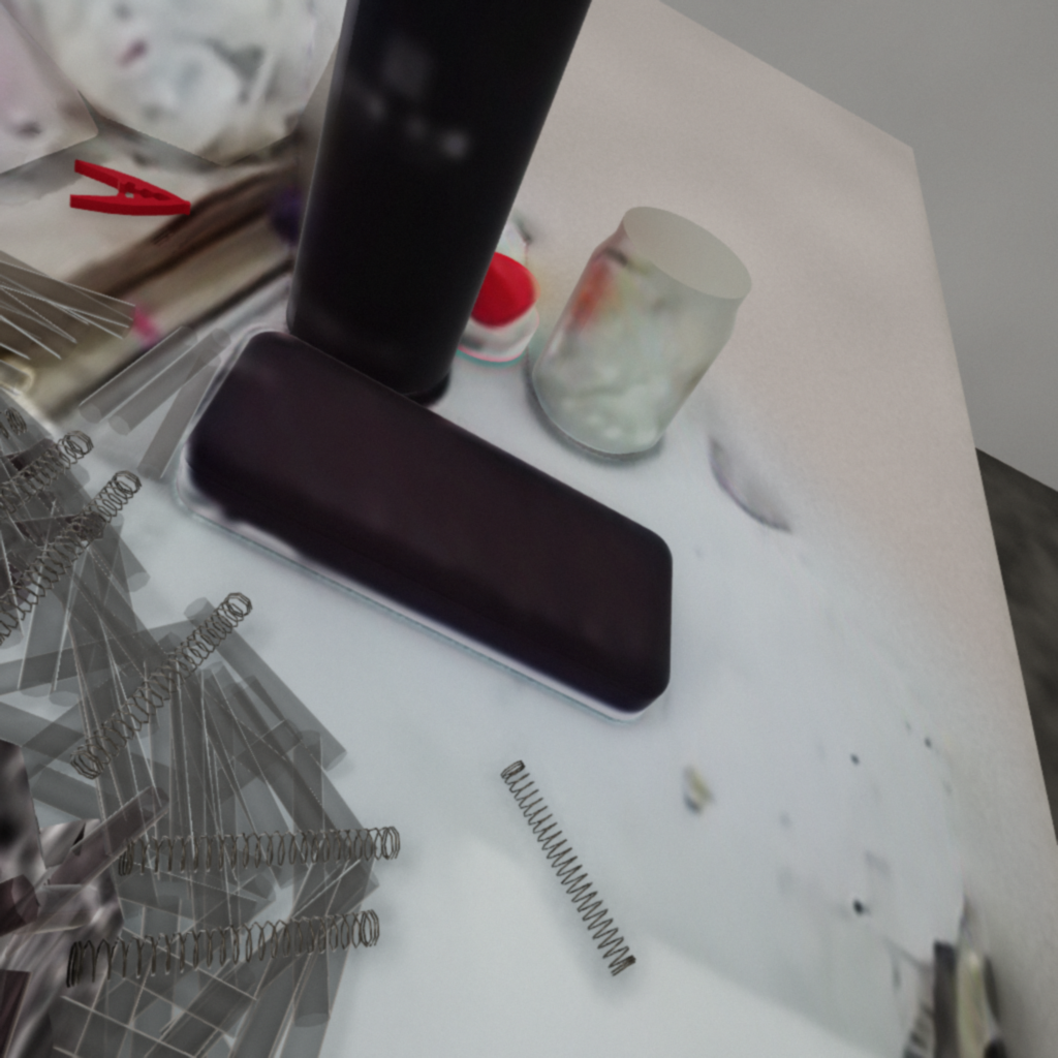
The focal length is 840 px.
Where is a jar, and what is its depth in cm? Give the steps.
Location: (611, 355)
Edge pixels: (584, 444), (697, 225)
Size in the image = √((697 - 584)² + (444 - 225)²) = 246 px
Actual size ≈ 9.4 cm
Depth = focal length × actual size / size in the image = 840 × 9.4 / 246 = 32.1 cm
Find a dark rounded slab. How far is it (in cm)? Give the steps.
Location: (308, 475)
Edge pixels: (208, 406), (671, 637)
Size in the image = √((671 - 208)² + (637 - 406)²) = 517 px
Actual size ≈ 15.8 cm
Depth = focal length × actual size / size in the image = 840 × 15.8 / 517 = 25.7 cm
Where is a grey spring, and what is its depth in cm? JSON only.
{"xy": [631, 958], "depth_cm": 20.7}
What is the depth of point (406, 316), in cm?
28.5
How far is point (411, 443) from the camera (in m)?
0.275
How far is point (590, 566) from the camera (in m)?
0.272
